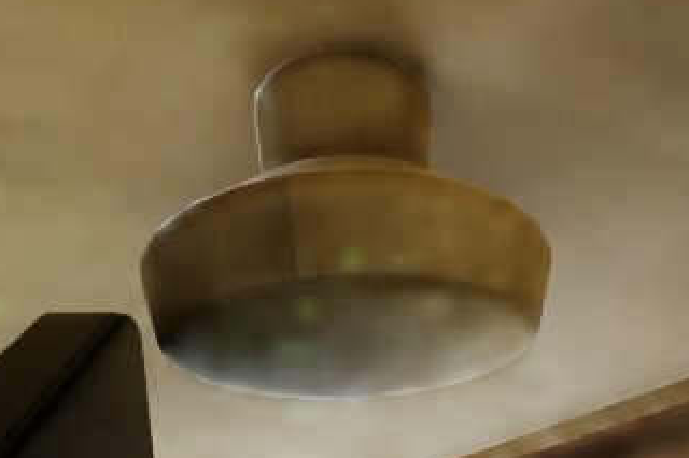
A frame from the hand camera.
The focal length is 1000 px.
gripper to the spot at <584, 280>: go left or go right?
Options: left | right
right
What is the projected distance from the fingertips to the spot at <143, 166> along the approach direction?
19 mm
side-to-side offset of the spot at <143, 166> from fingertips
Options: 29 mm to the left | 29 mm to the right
29 mm to the left
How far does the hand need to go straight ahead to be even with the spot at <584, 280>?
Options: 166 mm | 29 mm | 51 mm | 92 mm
51 mm
